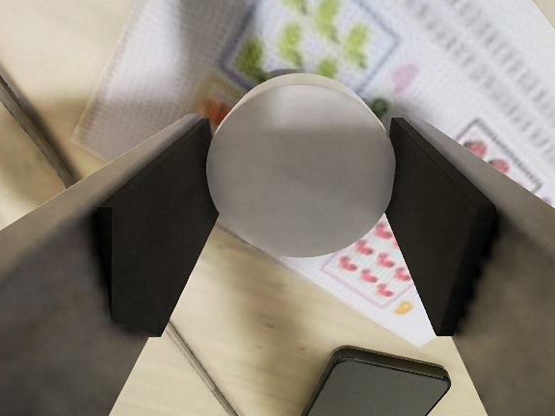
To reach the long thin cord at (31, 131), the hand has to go left.
